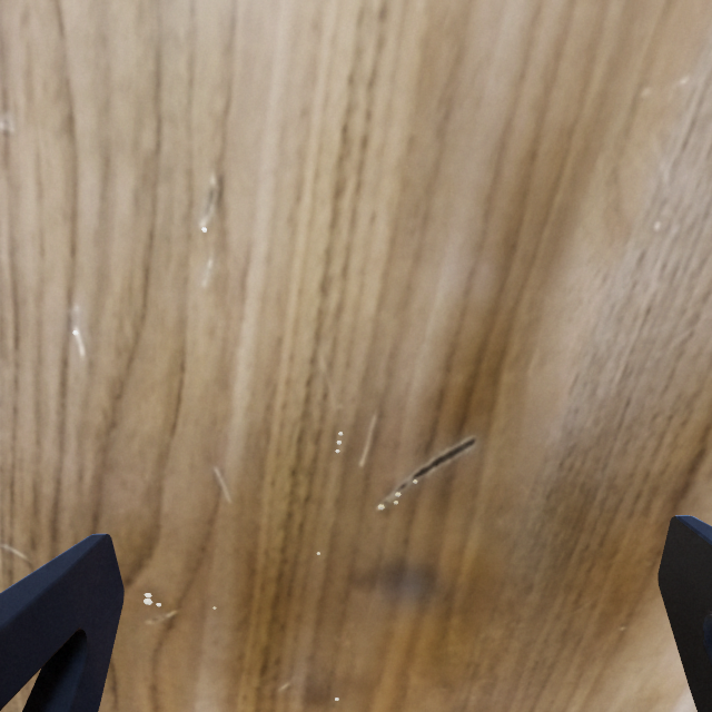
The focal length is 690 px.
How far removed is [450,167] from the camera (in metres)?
0.165

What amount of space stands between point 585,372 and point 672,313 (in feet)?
0.088

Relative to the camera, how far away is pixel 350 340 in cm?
18.7

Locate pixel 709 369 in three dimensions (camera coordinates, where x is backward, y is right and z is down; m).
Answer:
(-0.189, 0.097, 0.004)

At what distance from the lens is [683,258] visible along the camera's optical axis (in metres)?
0.175

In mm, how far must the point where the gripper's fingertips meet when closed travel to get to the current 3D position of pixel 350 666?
156

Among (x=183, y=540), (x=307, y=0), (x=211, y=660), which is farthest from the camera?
(x=211, y=660)

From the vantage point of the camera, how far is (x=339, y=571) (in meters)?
0.225

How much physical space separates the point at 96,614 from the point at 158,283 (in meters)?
0.096

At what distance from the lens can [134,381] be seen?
0.194 metres

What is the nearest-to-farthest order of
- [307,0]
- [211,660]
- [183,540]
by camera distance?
[307,0]
[183,540]
[211,660]

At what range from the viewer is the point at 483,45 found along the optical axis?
0.501ft

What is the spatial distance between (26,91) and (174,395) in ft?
0.278

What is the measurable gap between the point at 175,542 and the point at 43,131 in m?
0.128

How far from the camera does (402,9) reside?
0.150 meters

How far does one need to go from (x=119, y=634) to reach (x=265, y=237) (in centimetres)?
15.6

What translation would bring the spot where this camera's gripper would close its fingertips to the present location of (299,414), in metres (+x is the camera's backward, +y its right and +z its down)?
(-0.086, -0.021, -0.016)

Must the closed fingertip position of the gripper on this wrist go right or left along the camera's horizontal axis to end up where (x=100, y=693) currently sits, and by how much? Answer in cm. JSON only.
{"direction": "left", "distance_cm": 4.4}

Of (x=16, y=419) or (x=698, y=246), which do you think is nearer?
(x=698, y=246)

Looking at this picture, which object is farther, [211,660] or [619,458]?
[211,660]

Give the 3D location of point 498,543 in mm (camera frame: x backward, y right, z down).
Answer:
(-219, 46, 60)

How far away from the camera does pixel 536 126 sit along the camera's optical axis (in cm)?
16.0

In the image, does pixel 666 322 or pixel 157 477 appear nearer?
pixel 666 322

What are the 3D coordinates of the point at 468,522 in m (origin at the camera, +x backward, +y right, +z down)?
(-0.215, 0.035, 0.052)

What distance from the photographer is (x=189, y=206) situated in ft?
0.559

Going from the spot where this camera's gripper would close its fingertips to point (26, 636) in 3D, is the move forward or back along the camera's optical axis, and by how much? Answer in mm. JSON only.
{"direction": "back", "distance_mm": 27}

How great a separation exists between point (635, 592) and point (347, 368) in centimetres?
12.7
